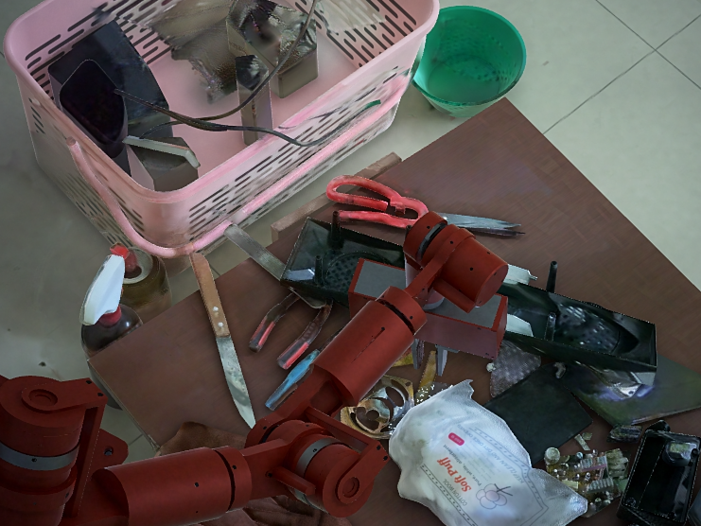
depth reading for the steel ruler at (236, 236)	2.70m
direct distance the spot at (411, 66)–the red black pliers at (296, 350)	0.45m
3D dist the black open box at (654, 485) to the spot at (439, 239)	0.44m
the spot at (183, 434) distance to camera	2.55m
camera range to the black open box at (654, 485)	2.51m
depth to the dark green triangular sheet at (676, 394)	2.57m
measured depth of the red black pliers at (296, 350)	2.60m
